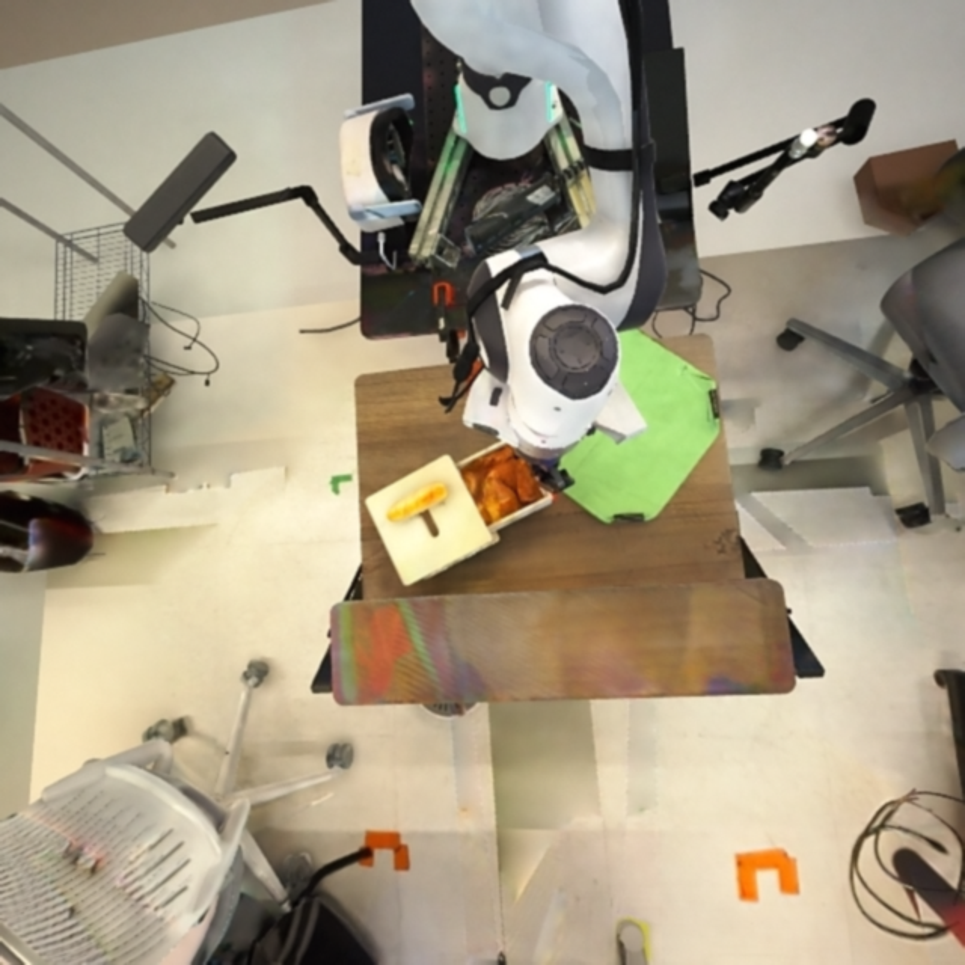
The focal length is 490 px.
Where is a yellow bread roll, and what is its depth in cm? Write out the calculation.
Location: (416, 504)
Edges: (386, 516), (446, 486)
Size in pixels = √((446 − 386)² + (516 − 486)²) = 67 px
True size ≈ 9.9 cm
Distance from the camera = focal length × true size ÷ size in pixels = 490 × 9.9 ÷ 67 = 72.4 cm
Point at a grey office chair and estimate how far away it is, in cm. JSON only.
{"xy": [935, 350], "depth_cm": 95.5}
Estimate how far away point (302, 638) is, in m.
1.58
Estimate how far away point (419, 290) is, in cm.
89.7
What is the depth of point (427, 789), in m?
1.47
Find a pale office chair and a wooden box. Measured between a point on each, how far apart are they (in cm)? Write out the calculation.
Pale office chair: pixel (131, 840), depth ≈ 98.8 cm
Wooden box: pixel (419, 536), depth ≈ 73.3 cm
Offset in the image plane ≈ 88.9 cm
Depth offset = 98.8 − 73.3 = 25.5 cm
Total distance = √(offset in the image plane² + depth offset²) = √(88.9² + 25.5²) = 92.5 cm
